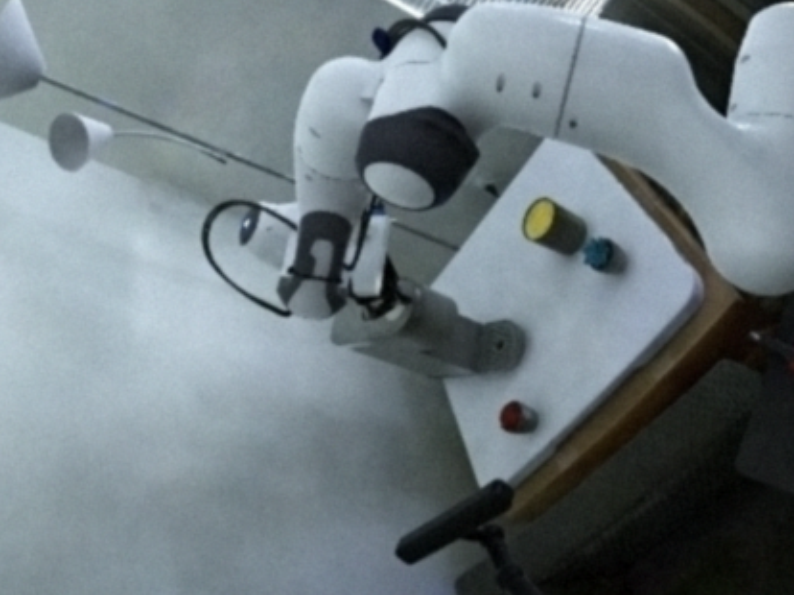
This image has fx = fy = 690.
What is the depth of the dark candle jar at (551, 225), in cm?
138.0
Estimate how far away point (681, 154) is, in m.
0.476
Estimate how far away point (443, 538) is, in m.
0.686
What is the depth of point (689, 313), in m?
1.042
